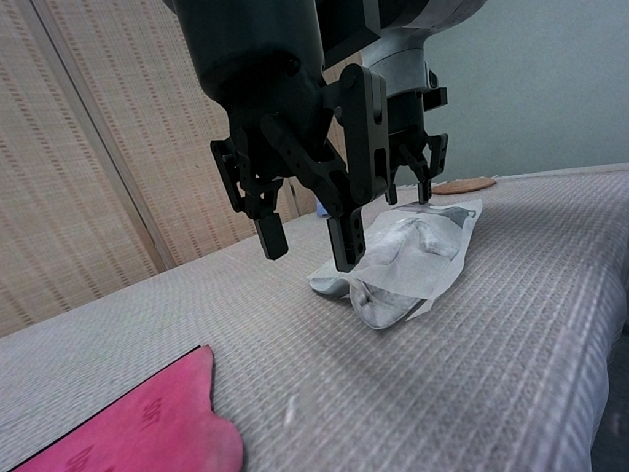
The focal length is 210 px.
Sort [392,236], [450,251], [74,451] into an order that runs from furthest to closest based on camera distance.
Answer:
[392,236]
[450,251]
[74,451]

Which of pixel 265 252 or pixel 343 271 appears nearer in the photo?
pixel 343 271

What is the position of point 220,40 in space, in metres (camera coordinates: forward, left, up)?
(0.096, 0.042, 0.088)

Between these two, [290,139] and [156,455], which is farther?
[156,455]

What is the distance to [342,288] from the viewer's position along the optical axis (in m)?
0.26

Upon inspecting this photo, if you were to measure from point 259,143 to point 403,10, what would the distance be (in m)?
0.20

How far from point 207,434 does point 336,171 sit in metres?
0.20

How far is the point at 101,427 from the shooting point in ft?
0.57

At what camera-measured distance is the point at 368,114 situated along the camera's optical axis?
0.302 feet

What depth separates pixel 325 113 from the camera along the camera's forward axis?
0.12 metres

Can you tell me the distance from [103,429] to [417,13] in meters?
0.47

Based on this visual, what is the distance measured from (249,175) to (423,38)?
32.7cm

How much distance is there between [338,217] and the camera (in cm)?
12.6

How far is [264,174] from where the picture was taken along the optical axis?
0.482ft

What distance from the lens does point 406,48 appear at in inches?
11.13

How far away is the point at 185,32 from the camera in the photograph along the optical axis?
10.6 centimetres

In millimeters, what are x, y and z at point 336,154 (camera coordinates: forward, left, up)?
(135, -14, 52)

